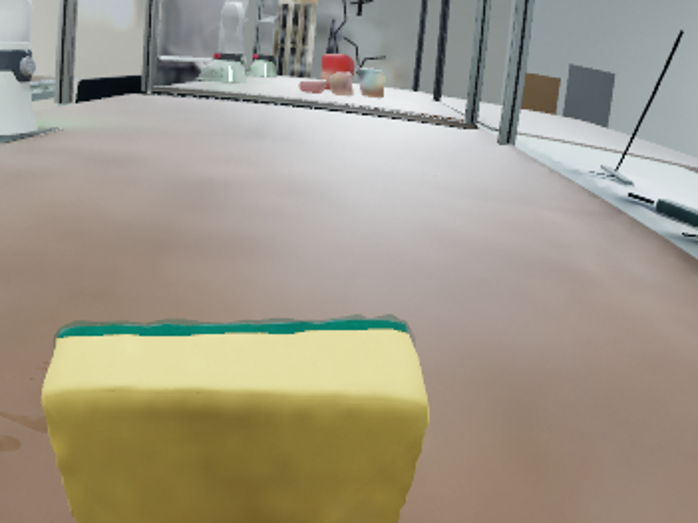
Let me know whether the surface at column 452, row 317 is farther from the camera than 20 cm. Answer: yes
Let me know whether the surface at column 301, row 410 is farther from the camera than 19 cm. Answer: no
Let me know whether the surface at column 100, row 279 is farther from the camera than 72 cm. Answer: no
Let me know whether the surface at column 321, row 305 is farther from the camera than 77 cm. Answer: no
Let me know whether the surface at column 82, row 420 is farther from the camera than 23 cm. Answer: no
Let me know whether the surface at column 277, row 468 is farther from the camera than 20 cm. Answer: no
Measure the surface at column 82, row 420 to the surface at column 321, row 305, straight line. Measure in centimeters. Answer: 32.0
Let me know the depth of the surface at column 126, row 442. Measure in centimeters. Answer: 9.9
